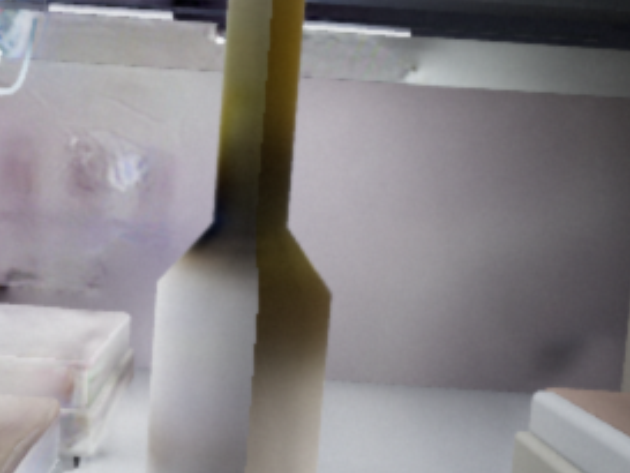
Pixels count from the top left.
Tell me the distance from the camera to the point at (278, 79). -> About 12.2 centimeters
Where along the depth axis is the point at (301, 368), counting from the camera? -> About 11.8 centimeters
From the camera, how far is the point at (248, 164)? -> About 12.1 centimeters
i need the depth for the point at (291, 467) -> About 11.8 centimeters
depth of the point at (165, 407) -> About 11.8 centimeters
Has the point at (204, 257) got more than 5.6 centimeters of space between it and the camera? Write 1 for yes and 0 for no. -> 1
